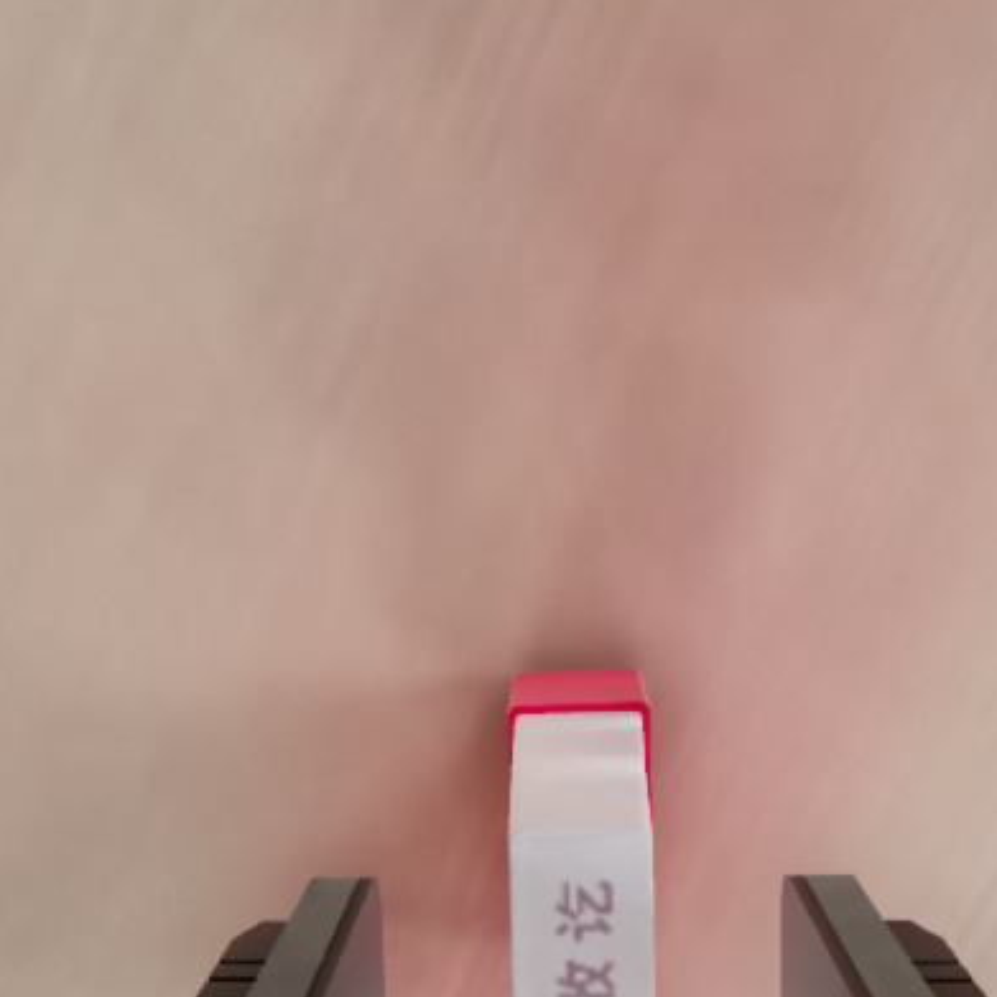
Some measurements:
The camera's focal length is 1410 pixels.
The gripper-frame move from the fingertips to point x=108, y=521 is 6.5 centimetres left, 4.3 centimetres up and 5.1 centimetres forward.
To line up on point x=327, y=98, the camera view shows the gripper should go up.
The side of the gripper that point x=327, y=98 is on is the left.
The distance from the camera to point x=327, y=98 comes out to 18.5 centimetres.
